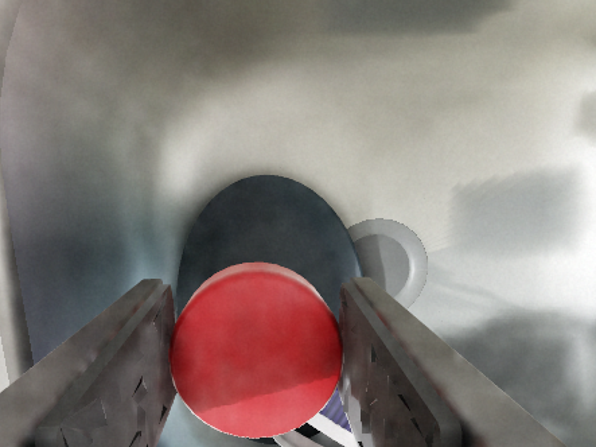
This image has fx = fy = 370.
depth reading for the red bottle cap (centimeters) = 6.8
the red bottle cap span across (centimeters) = 3.3
